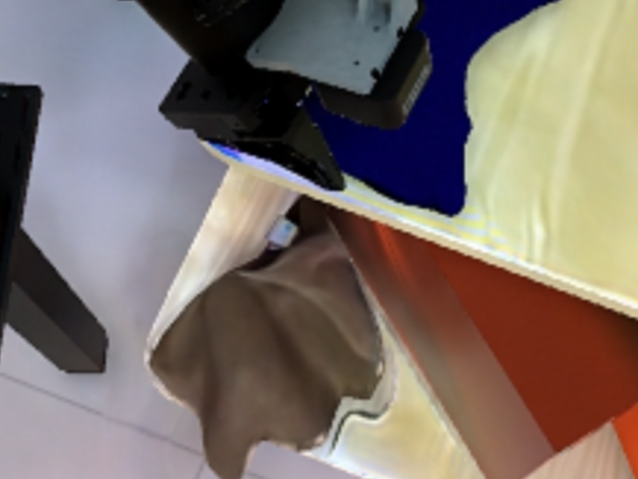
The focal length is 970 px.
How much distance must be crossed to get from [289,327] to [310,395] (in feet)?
0.21

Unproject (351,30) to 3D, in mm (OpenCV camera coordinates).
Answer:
(15, -92, 423)

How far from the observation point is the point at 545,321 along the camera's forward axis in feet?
2.10

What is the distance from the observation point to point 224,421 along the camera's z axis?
881 mm

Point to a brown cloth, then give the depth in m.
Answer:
(233, 368), 0.889 m

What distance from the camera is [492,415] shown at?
0.72 metres

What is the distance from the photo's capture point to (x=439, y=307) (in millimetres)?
709

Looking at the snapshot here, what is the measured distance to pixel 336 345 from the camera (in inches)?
34.11

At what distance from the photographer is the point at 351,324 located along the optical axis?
0.87 m

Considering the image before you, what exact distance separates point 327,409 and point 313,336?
0.227ft

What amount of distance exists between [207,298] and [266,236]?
86 millimetres

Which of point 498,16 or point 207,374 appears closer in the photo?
point 498,16

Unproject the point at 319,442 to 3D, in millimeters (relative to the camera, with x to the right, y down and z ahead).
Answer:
(1, 178, 869)

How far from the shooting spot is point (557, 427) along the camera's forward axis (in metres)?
0.62

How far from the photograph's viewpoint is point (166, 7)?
0.43 m

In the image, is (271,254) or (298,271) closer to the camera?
(298,271)

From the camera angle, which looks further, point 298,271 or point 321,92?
point 298,271

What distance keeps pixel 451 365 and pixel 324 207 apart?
0.23 metres
